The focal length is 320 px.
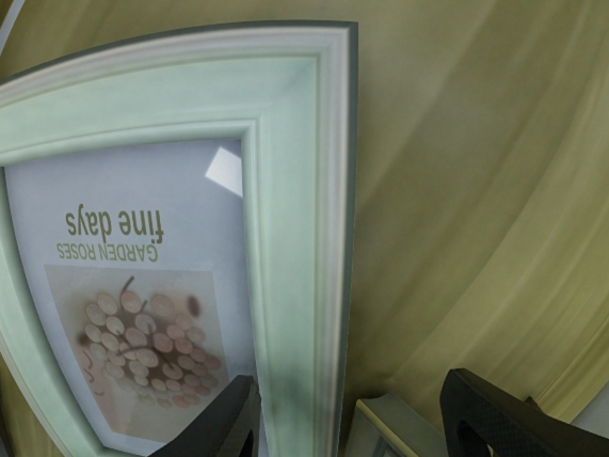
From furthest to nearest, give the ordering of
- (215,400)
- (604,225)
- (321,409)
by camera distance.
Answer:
(604,225) > (321,409) > (215,400)

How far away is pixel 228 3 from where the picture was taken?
91mm

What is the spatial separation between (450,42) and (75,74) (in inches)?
4.69

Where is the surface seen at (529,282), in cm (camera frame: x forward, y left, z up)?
(12.4, -10.6, -2.5)

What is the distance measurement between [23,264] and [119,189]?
5.7 centimetres

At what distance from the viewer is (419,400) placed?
0.14 m

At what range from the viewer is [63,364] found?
0.10 m

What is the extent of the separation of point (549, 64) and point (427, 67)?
6.1 cm

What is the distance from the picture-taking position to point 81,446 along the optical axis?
0.11 m

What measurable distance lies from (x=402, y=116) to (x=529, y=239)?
0.262 feet

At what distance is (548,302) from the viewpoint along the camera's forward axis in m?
0.13

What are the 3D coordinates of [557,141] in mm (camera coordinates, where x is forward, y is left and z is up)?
(105, -109, 38)

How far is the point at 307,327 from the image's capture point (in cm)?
8.1

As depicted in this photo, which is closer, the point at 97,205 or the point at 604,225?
the point at 97,205

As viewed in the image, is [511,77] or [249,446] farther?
[511,77]

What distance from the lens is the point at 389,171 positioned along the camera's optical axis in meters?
0.11

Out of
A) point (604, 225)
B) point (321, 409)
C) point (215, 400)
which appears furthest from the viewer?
point (604, 225)

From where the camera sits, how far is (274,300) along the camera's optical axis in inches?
3.29

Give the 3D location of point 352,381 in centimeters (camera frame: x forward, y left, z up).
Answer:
(13.7, -2.2, -7.1)

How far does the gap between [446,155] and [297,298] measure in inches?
2.95

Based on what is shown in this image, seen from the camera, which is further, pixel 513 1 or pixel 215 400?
pixel 513 1

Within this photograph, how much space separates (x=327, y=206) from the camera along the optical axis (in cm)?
6.9
